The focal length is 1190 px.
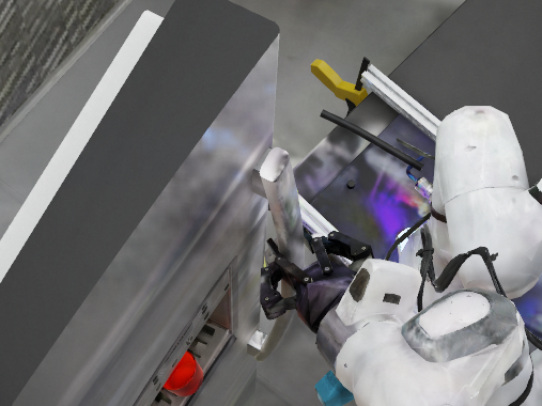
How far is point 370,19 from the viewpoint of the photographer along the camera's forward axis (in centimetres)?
295.6

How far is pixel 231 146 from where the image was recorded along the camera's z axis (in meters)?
1.023

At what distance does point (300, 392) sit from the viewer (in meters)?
2.626

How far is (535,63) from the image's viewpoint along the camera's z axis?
1.979 m

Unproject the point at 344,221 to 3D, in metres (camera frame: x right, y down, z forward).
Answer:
(0.115, 0.029, 1.855)

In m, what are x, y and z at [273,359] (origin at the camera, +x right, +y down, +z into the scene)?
(0.005, 0.348, 2.651)

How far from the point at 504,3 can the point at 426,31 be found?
0.936m

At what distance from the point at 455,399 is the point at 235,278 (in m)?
0.398

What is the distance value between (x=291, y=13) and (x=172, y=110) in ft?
6.806

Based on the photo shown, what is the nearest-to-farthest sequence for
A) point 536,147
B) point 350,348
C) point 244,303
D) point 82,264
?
point 82,264, point 350,348, point 244,303, point 536,147

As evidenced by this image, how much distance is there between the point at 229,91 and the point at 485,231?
1.985 ft

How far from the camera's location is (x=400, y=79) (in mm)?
1961

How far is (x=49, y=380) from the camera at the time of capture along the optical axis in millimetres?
905

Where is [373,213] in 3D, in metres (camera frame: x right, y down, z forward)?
(0.160, 0.016, 1.861)

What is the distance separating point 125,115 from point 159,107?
0.090ft

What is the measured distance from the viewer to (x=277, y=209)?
121.6 centimetres

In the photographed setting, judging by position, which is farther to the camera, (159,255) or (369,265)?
(369,265)

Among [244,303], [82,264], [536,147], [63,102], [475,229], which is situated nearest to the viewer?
[82,264]

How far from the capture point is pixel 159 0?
296.1cm

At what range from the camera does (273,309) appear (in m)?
1.292

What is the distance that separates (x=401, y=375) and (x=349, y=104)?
38.25 inches

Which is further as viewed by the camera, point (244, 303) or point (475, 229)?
point (244, 303)

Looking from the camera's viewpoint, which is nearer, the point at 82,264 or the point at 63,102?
the point at 82,264
